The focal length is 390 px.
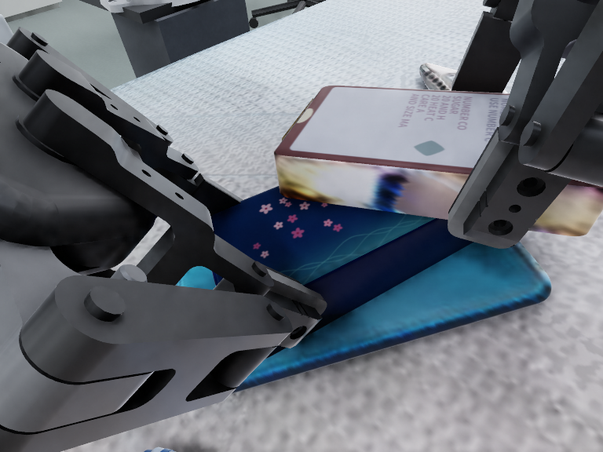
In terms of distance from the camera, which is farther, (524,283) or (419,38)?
(419,38)

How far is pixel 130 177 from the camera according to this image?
0.083 metres

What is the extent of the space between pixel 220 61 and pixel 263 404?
0.332m

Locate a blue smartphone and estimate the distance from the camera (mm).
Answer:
[508,286], 167 mm

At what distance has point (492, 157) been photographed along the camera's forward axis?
0.105m

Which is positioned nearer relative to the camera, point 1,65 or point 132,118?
point 1,65

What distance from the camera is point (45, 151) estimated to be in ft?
0.248

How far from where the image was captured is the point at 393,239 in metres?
0.147

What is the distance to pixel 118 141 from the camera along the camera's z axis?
86mm

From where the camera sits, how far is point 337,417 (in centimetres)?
14.3

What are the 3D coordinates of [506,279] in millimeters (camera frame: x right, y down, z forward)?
(88, 23, 169)

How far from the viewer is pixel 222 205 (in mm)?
163

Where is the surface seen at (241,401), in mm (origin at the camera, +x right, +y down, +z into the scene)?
(-23, 67, 150)

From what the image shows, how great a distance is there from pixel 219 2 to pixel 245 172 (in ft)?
1.310

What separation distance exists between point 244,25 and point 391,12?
0.239 metres

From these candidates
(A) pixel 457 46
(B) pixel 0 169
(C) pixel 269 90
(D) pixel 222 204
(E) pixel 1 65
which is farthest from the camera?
(A) pixel 457 46

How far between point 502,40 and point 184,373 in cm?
17.8

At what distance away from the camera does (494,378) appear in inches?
5.85
